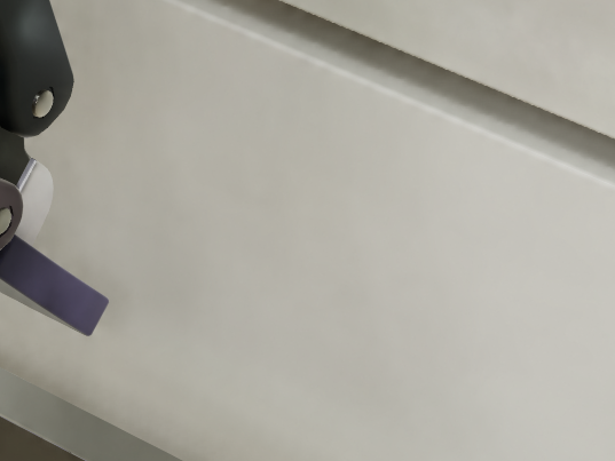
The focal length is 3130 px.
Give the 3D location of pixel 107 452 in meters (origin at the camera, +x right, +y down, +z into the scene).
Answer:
(-0.034, 0.038, 0.536)

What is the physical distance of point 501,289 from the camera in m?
0.51

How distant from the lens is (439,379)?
520mm

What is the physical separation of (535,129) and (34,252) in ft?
0.27

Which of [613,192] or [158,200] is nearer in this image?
[613,192]

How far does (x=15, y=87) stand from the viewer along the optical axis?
0.47m

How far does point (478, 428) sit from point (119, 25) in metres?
0.09

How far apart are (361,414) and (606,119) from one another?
0.08 m

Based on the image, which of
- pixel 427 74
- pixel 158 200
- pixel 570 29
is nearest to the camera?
pixel 570 29

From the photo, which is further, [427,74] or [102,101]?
[102,101]

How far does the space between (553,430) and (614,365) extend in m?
0.02

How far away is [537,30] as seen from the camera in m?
0.48

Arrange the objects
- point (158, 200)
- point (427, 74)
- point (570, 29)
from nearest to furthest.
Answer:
1. point (570, 29)
2. point (427, 74)
3. point (158, 200)

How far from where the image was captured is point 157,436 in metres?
0.57

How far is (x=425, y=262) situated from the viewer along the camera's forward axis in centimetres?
51.4

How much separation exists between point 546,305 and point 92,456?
86 mm

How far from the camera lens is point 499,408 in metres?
0.52

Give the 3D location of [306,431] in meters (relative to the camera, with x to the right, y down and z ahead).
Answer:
(0.000, 0.035, 0.543)

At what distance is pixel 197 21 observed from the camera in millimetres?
526

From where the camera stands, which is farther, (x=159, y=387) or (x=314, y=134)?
(x=159, y=387)

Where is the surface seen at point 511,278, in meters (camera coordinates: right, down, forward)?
(0.033, 0.008, 0.504)

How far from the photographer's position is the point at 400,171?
1.674 feet
